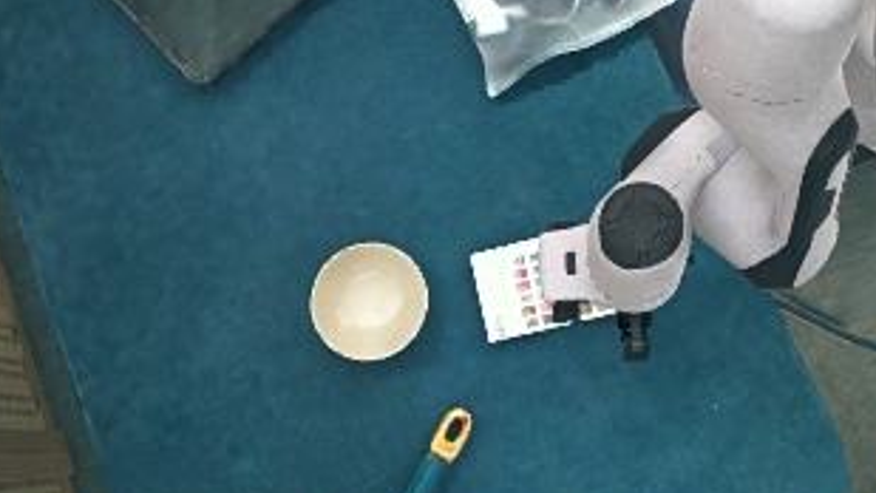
<question>For a two-finger grasp, how wide is the beige bowl, in m?</question>
<answer>0.12 metres</answer>
